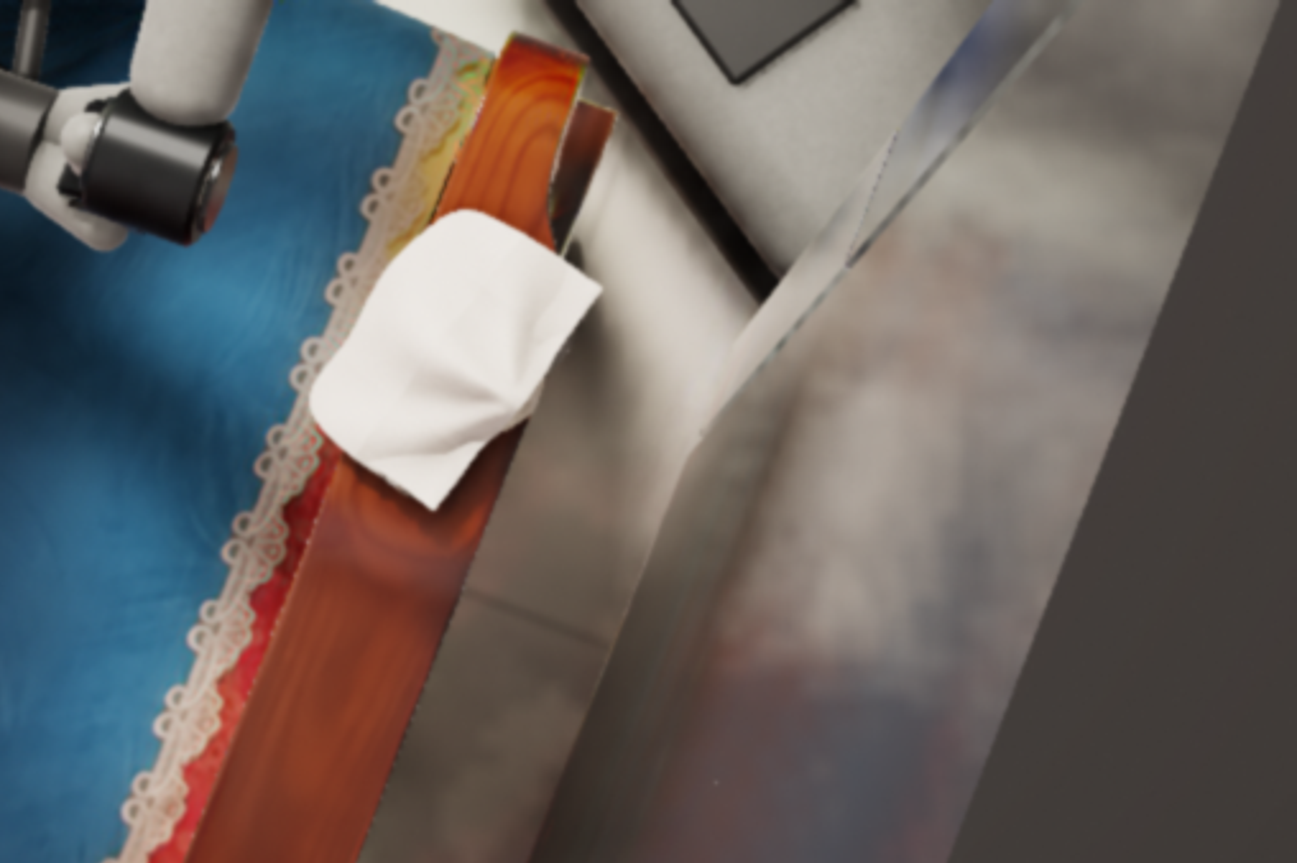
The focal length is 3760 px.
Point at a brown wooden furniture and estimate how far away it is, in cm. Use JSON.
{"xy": [402, 606], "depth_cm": 179.8}
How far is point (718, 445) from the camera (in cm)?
205.6
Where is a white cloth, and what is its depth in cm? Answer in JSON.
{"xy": [422, 376], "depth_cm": 176.5}
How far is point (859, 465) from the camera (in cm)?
114.5
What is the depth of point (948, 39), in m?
2.25
